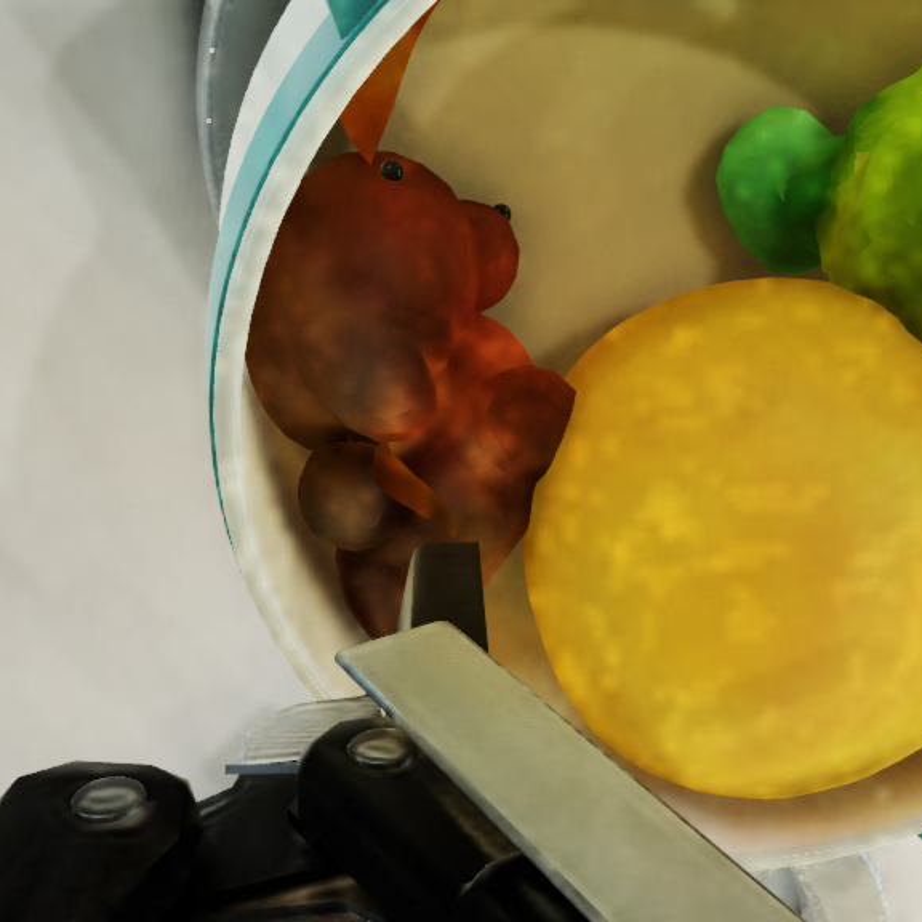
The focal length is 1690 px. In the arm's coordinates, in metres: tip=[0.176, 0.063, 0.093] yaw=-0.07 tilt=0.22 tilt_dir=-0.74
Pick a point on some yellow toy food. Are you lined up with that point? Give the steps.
Yellow toy food: pixel (732, 545)
Spot straight below the gripper: (792, 546)
Gap right in the image ~ -0.005 m
Gap up in the image ~ 0.000 m
Image right, in the arm's axes = (cos(yaw), sin(yaw)) = (cos(-0.07), sin(-0.07)) = (0.998, -0.070)
Image up, in the arm's axes = (-sin(yaw), cos(yaw)) = (0.070, 0.998)
Move = gap right * image right + gap up * image up = -0.005 * (0.998, -0.070) + 0.000 * (0.070, 0.998) = (-0.005, 0.000) m
New position = tip + move = (0.176, 0.063) + (-0.005, 0.000) = (0.171, 0.063) m
Length of the move = sqrt((-0.005)**2 + 0.000**2) = 0.005 m
Lined up (within 0.02 m)? 0.005 < 0.02, so yes
